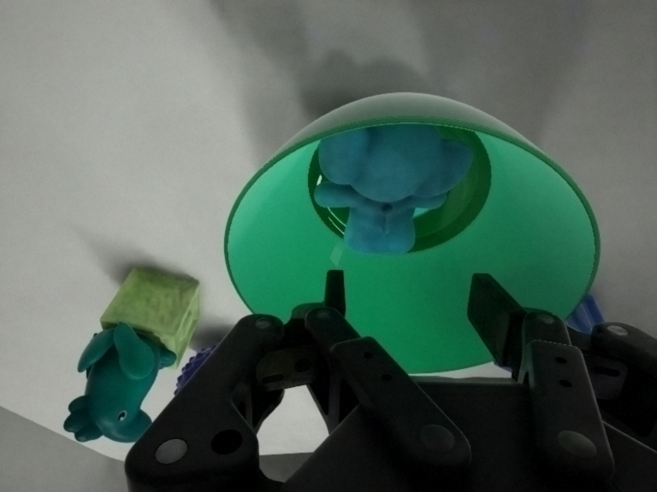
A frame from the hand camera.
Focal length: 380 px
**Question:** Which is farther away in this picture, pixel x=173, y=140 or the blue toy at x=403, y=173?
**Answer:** The farther one is pixel x=173, y=140.

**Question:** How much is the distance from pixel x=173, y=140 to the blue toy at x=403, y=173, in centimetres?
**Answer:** roughly 13.9 cm

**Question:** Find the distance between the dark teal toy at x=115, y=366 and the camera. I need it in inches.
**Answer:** Its depth is about 10.1 in.

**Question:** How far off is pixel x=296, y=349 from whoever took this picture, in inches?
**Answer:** Estimated at 4.5 in.

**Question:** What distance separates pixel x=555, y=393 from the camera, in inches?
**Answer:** Depth: 3.2 in.

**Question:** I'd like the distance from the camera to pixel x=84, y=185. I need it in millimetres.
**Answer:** The camera is 260 mm from pixel x=84, y=185.

